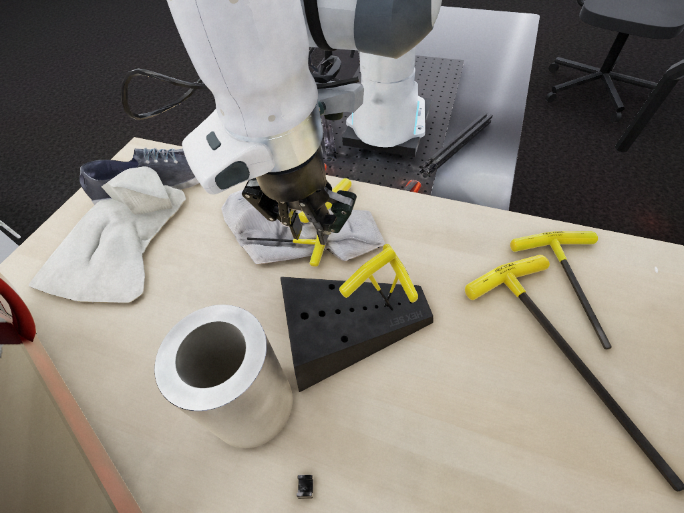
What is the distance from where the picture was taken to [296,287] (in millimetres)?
511

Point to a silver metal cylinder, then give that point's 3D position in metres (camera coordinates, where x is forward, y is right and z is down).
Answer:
[256, 398], at (0.345, -0.078, 0.128)

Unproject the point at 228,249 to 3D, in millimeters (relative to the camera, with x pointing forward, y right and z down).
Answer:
(615, -183, -11)

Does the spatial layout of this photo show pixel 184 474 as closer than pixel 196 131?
No

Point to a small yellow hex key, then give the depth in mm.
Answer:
(355, 282), 433 mm

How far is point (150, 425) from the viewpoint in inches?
18.01

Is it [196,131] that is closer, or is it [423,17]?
[423,17]

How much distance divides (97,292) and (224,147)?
0.379m

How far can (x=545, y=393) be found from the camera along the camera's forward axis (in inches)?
18.01

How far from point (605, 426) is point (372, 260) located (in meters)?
0.324

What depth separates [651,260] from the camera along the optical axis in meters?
0.562

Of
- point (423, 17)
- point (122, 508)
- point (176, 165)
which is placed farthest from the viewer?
point (176, 165)

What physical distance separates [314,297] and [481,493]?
28.7 centimetres

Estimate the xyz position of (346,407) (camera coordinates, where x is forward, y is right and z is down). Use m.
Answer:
(0.458, 0.005, 0.182)

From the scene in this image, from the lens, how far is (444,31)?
129.9 cm

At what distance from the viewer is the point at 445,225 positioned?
0.623 metres

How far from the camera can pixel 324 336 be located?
0.471 m

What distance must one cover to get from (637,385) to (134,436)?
602 millimetres

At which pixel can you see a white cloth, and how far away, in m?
[83, 266], 0.581 m

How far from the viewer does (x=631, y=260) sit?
56.5 cm
